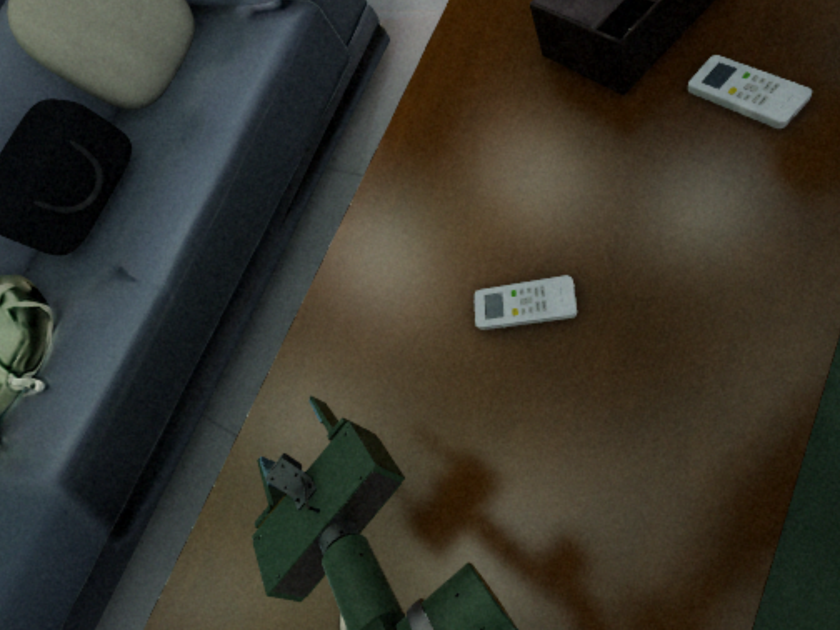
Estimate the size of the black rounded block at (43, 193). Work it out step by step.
Physical size ≈ 34.7 cm
Edge pixels: (16, 241), (91, 110)
Size in pixels = √((91 - 16)² + (241 - 110)²) = 151 px
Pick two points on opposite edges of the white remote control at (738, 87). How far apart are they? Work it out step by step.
Physical size ≈ 13.4 cm
Edge pixels: (696, 72), (799, 110)
Size in pixels = √((799 - 696)² + (110 - 72)²) = 110 px
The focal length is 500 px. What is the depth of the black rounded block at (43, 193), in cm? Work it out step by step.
Distance = focal length × physical size / size in pixels = 500 × 34.7 / 151 = 114.9 cm
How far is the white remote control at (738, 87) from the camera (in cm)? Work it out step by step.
Distance = focal length × physical size / size in pixels = 500 × 13.4 / 110 = 60.9 cm
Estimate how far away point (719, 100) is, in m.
0.651
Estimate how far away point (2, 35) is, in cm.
123.6
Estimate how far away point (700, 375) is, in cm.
56.6
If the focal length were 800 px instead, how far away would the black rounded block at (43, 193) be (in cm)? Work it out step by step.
Distance = focal length × physical size / size in pixels = 800 × 34.7 / 151 = 183.8 cm
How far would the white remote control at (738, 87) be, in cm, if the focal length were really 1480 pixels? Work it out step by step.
Distance = focal length × physical size / size in pixels = 1480 × 13.4 / 110 = 180.3 cm
